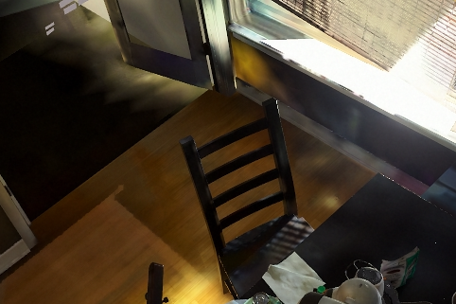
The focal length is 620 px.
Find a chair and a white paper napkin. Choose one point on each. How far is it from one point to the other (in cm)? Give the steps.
Chair: pixel (254, 247), depth ≈ 262.7 cm
White paper napkin: pixel (296, 276), depth ≈ 216.5 cm
Offset in the image plane ≈ 11.0 cm
Depth offset = 262.7 − 216.5 = 46.2 cm
Straight-line distance = √(offset in the image plane² + depth offset²) = √(11.0² + 46.2²) = 47.5 cm
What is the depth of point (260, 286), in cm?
217.2
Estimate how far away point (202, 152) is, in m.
2.359
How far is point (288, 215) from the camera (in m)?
2.698
